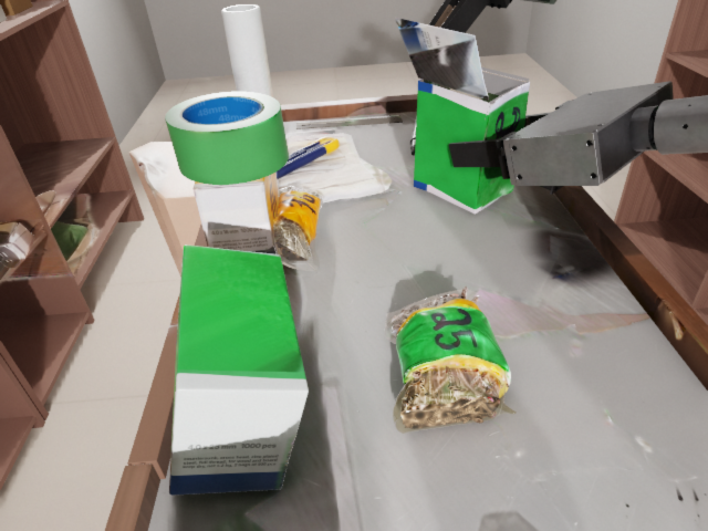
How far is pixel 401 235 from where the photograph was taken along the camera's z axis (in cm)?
55.8

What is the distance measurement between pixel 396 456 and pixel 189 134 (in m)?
0.308

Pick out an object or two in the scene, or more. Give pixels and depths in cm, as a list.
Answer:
- white roll (248,17): 65.6 cm
- green box (218,321): 30.7 cm
- green tape roll (218,136): 44.2 cm

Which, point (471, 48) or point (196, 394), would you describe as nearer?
point (196, 394)

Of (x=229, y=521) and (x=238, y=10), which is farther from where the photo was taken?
(x=238, y=10)

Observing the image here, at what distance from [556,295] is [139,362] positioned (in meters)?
1.648

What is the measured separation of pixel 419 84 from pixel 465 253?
7.38 inches

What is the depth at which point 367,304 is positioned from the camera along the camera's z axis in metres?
0.472

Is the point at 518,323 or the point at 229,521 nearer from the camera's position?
the point at 229,521

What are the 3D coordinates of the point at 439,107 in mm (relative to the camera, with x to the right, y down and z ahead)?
(90, -166, 550)

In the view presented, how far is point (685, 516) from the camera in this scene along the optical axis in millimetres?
308

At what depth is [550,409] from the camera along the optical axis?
37.2 centimetres

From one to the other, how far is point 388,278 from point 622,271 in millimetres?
214

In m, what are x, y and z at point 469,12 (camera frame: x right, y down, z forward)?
(0.111, -0.243, 0.503)

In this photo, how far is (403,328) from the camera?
404mm

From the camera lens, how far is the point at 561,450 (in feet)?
1.135

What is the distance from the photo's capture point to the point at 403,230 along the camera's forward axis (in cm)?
56.5

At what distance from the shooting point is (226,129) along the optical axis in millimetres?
441
